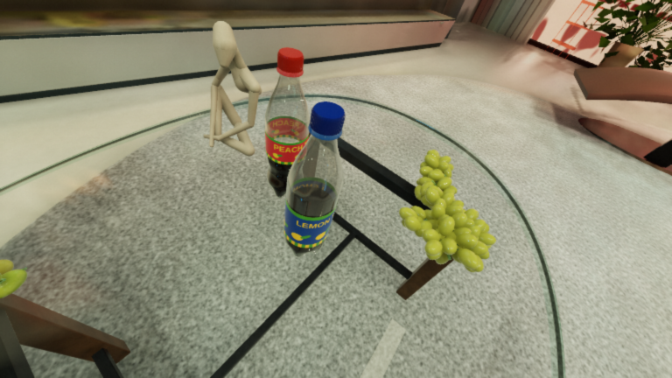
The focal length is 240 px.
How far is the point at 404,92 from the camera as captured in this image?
168.6 cm

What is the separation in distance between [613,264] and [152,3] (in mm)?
2427

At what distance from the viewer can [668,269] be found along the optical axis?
39.66 inches

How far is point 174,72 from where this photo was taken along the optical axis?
1.274 m

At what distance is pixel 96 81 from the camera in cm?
111.4

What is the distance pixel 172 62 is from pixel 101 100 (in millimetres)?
359

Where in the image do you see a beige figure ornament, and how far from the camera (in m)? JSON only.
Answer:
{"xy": [230, 55], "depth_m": 0.356}

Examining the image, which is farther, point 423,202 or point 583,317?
point 583,317

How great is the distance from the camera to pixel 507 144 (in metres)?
1.455

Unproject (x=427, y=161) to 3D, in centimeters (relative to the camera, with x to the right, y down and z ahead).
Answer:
(18.6, -5.6, 49.6)

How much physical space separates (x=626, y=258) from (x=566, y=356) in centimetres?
64.3

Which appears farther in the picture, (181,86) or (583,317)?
(181,86)

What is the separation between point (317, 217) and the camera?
0.273 meters

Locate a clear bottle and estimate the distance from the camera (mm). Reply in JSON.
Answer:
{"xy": [324, 178], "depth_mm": 237}

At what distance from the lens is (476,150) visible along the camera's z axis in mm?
1350

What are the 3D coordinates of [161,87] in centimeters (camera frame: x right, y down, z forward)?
(-88.9, -51.5, 124.3)

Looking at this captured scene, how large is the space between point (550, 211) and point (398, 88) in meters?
1.135

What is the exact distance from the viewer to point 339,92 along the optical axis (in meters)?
1.521

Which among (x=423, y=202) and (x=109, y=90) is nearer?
(x=423, y=202)
